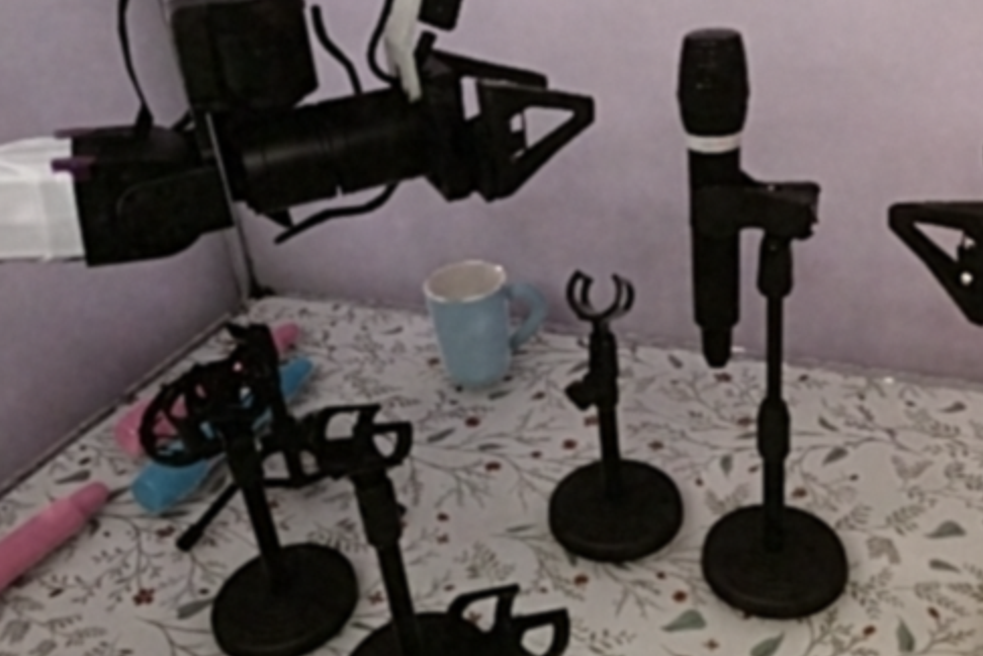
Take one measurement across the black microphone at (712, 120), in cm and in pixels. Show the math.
Actual size ~ 9.6 cm
Edges: (712, 28), (712, 183)
Size in the image = 183 - 28 = 155 px
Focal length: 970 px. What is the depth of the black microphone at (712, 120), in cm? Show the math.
Depth = focal length * actual size / size in the image = 970 * 9.6 / 155 = 60.1 cm
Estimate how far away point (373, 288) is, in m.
1.221
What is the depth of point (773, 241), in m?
0.626
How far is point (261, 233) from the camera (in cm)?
125.7
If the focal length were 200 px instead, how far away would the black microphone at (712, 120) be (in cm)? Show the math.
Depth = focal length * actual size / size in the image = 200 * 9.6 / 155 = 12.4 cm
